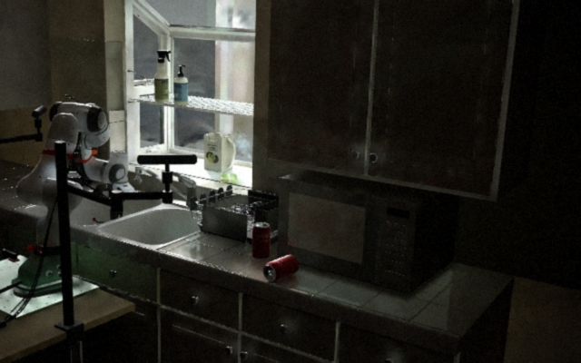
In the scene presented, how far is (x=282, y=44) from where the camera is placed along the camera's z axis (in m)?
2.230

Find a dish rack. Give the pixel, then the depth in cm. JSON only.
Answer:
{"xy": [234, 220], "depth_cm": 261.1}

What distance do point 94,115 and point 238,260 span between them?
791 millimetres

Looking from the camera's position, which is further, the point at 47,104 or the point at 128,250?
the point at 47,104

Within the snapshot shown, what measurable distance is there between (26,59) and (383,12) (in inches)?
81.30

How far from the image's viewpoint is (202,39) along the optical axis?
3.478m

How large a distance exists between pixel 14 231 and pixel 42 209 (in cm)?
15.8

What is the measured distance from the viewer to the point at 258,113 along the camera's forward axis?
2.852 m

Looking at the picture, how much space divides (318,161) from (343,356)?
628mm

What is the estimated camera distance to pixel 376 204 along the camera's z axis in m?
2.187

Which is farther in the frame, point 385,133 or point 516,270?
point 516,270

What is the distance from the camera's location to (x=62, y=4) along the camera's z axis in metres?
3.354

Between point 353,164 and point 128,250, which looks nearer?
point 353,164

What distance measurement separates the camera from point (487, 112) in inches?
75.40

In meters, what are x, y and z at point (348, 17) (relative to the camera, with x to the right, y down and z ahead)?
(0.176, -0.500, 2.084)

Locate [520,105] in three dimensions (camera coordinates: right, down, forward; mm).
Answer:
(695, -229, 2063)

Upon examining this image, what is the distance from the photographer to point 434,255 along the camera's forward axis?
2.307 m

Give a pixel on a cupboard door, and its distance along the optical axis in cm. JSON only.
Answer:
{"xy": [311, 63], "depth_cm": 218.2}

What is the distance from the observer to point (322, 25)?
2.135 metres

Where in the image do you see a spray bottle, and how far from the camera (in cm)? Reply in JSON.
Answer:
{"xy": [162, 86], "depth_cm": 327.9}
